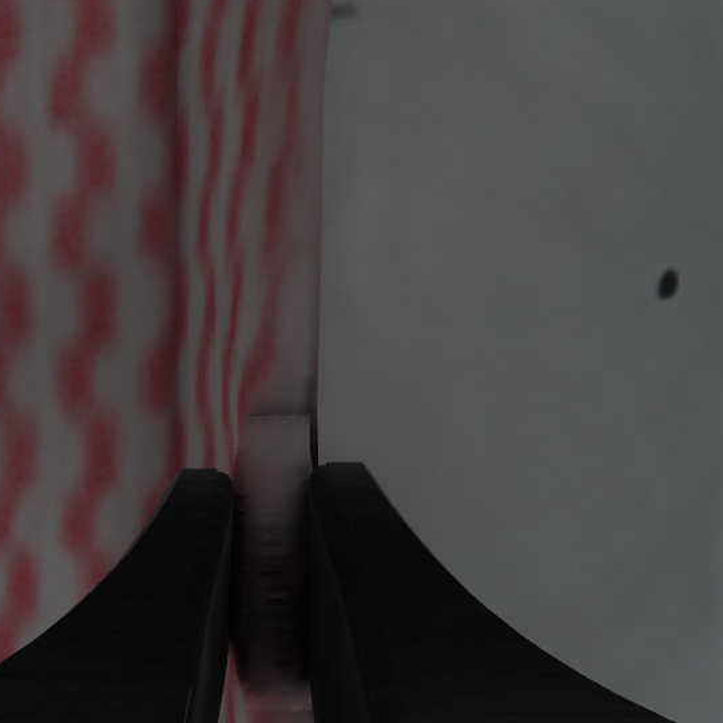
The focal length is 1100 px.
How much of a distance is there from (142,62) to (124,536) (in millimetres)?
77

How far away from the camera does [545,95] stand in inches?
7.83

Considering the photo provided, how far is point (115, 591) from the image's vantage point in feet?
0.30

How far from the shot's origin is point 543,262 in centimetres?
19.9

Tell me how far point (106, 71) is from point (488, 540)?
0.10 meters

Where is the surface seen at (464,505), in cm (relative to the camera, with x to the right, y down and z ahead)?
(1.8, 2.6, 19.8)

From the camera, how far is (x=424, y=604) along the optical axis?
91mm

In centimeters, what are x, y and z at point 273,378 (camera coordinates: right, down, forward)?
(-1.1, 0.2, 13.1)

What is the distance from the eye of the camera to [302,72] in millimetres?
137

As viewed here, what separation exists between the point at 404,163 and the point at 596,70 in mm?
37

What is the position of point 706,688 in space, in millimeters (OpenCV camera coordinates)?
(62, 59, 201)

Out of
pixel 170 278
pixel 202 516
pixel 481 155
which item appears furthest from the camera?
pixel 481 155

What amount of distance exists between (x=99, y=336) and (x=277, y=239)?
2.13 inches

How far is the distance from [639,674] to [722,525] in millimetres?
30

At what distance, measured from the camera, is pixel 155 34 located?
0.584 feet

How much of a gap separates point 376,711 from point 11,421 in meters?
0.13

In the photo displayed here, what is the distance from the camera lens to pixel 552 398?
0.20 metres

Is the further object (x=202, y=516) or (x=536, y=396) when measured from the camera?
(x=536, y=396)

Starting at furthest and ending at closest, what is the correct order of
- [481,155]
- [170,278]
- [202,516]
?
[481,155]
[170,278]
[202,516]

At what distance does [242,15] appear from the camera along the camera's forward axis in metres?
0.16

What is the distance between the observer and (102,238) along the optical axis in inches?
7.07

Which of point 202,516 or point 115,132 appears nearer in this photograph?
point 202,516
